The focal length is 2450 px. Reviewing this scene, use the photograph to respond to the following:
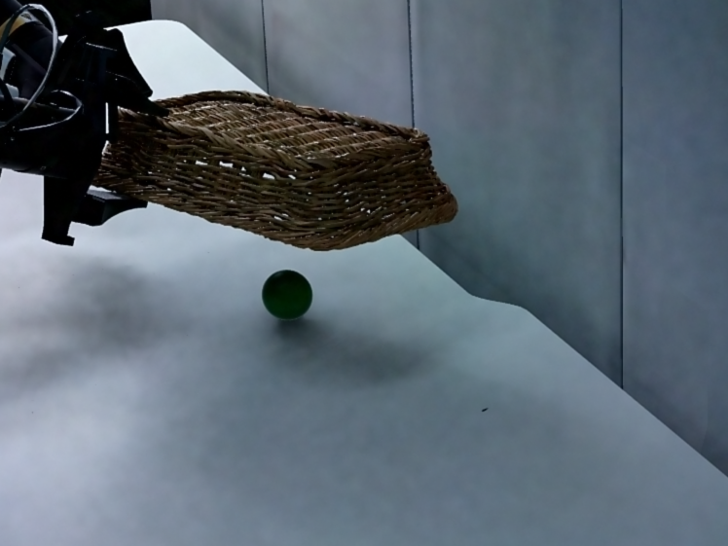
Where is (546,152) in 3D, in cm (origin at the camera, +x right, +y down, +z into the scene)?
(15.6, -10.3, 209.6)

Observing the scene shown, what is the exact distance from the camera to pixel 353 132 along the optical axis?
2.065 metres

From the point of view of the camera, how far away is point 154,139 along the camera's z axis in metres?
2.044

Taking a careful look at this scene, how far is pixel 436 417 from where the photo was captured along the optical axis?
1.967 meters

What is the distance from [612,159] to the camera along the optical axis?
1985mm

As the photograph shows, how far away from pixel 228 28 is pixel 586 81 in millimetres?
887

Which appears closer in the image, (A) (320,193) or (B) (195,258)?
(A) (320,193)

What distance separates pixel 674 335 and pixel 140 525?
0.453 metres

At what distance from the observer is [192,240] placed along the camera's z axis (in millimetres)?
2307

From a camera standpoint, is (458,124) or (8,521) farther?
(458,124)

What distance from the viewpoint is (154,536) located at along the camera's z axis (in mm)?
1816

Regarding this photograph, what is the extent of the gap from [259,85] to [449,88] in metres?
0.531

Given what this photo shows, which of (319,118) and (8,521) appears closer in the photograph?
(8,521)

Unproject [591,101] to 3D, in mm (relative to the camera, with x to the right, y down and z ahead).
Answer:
(185, -140, 1999)

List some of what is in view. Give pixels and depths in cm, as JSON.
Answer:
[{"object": "brown wicker basket", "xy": [340, 152], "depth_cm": 199.3}, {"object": "green ball", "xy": [280, 286], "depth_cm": 211.4}]

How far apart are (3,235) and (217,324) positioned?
0.305 meters

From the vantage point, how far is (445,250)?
2.346 m

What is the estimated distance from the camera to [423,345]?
6.842ft
